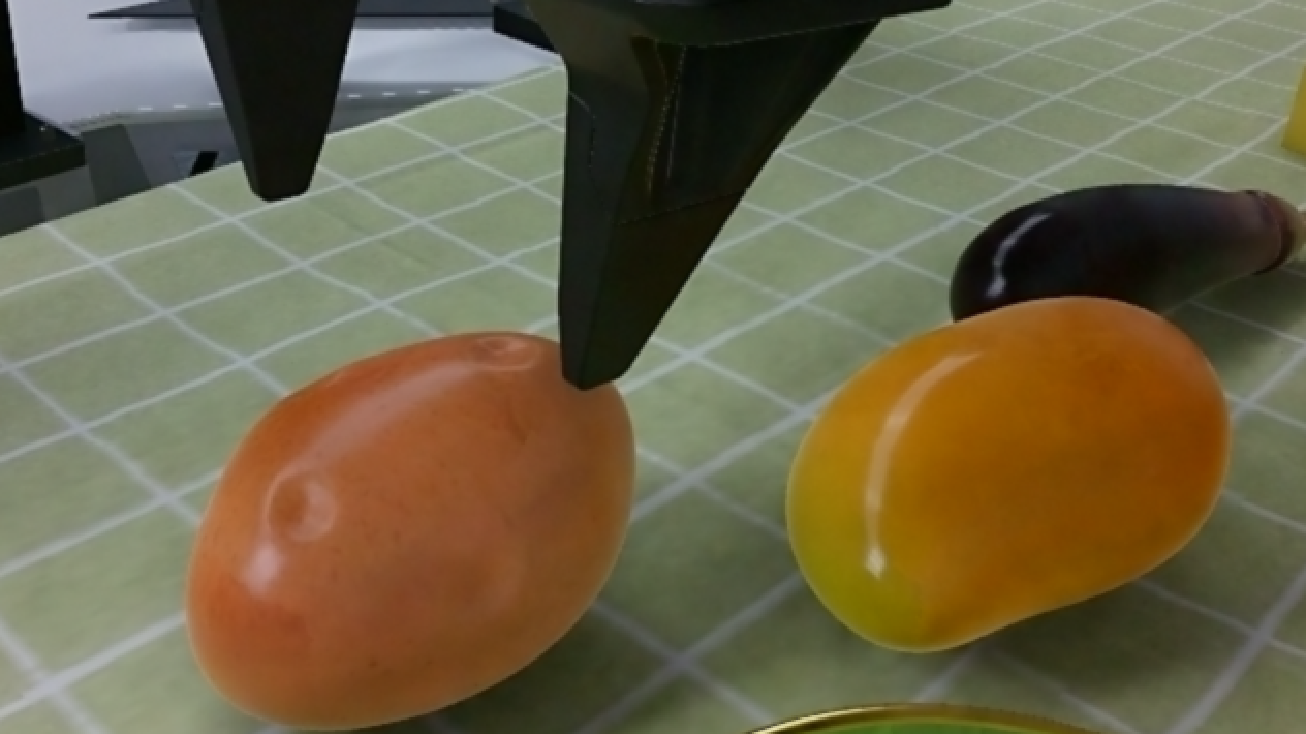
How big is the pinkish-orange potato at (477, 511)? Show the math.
Actual size: about 8.7 cm
Edge pixels: (186, 595), (636, 466)
Size in the image = sqrt((636 - 186)^2 + (595 - 466)^2) = 468 px
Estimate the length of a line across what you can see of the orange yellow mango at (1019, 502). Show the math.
Actual size: about 5.9 cm
Edge pixels: (954, 323), (1057, 607)
Size in the image = sqrt((1057 - 954)^2 + (607 - 323)^2) = 302 px
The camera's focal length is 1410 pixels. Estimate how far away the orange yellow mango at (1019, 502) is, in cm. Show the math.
Distance = focal length * actual size / size in the image = 1410 * 5.9 / 302 = 27.5 cm
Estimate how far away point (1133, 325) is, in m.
0.30
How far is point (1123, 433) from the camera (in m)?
0.27
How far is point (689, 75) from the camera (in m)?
0.19
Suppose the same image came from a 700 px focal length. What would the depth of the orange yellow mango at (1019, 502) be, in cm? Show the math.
Distance = focal length * actual size / size in the image = 700 * 5.9 / 302 = 13.7 cm
